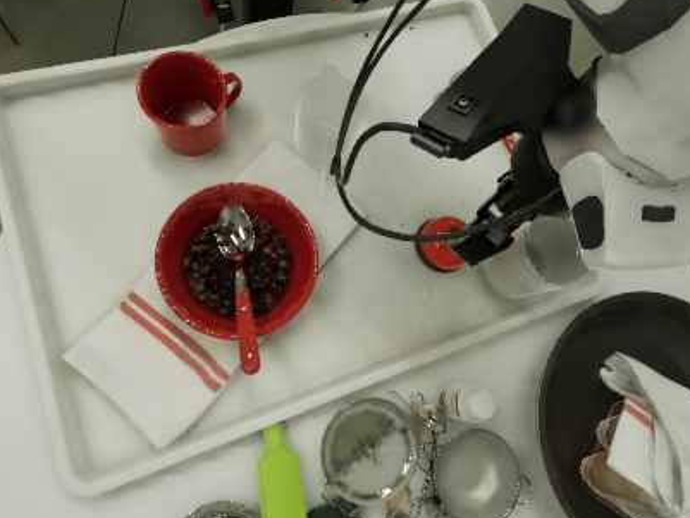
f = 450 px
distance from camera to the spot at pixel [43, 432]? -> Depth: 0.435 m.
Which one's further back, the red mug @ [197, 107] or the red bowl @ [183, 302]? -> The red mug is farther.
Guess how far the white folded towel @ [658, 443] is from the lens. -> I'd say 0.468 m.
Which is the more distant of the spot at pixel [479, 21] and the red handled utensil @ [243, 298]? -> The spot at pixel [479, 21].
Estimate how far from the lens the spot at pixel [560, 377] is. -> Close to 0.561 m.
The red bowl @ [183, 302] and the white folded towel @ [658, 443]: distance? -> My estimate is 0.501 m.
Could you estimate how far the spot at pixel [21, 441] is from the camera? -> That's 0.430 m.
